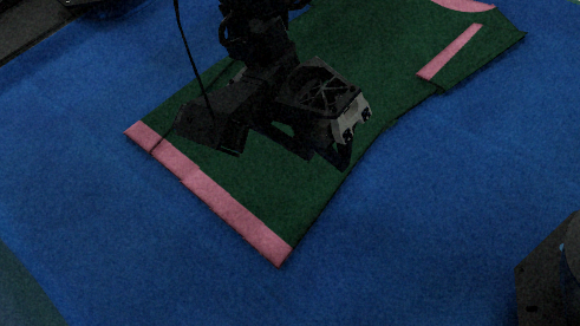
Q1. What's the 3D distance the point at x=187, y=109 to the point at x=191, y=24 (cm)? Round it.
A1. 48 centimeters

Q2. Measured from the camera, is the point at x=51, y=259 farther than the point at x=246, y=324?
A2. yes

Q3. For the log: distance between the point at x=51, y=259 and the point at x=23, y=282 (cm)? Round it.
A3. 6 centimeters

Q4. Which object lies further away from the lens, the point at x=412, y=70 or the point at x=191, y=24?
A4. the point at x=191, y=24

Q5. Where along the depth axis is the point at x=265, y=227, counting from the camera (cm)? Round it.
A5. 89 centimeters

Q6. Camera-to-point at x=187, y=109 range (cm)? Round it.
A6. 73 centimeters

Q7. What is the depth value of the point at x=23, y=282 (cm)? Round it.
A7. 88 centimeters

